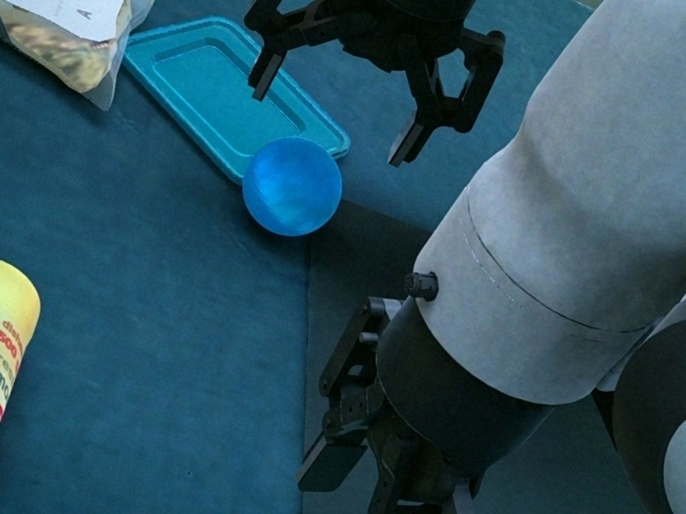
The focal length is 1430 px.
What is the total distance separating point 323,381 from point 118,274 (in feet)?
0.675

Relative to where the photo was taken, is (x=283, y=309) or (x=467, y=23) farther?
(x=467, y=23)

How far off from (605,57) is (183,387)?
1.295ft

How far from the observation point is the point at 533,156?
1.635 ft

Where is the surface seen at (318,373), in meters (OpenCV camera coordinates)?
(-0.014, 0.069, 0.846)

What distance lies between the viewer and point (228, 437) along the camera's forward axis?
78.5 cm

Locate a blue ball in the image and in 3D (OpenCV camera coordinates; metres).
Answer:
[295,204], at (-0.029, -0.032, 0.878)

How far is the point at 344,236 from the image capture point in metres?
0.944

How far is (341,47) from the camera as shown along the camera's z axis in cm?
110.4

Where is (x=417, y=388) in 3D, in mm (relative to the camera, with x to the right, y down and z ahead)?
(29, 52, 565)

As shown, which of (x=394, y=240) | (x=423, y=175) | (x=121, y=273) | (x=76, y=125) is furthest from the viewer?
(x=423, y=175)

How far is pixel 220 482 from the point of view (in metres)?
0.762

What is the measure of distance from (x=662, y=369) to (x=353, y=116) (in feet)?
2.132

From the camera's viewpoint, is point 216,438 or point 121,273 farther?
point 121,273

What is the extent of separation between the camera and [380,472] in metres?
0.627

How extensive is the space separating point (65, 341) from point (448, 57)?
1.628 ft

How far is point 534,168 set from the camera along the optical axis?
49.8 cm

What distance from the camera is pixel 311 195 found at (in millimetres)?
879
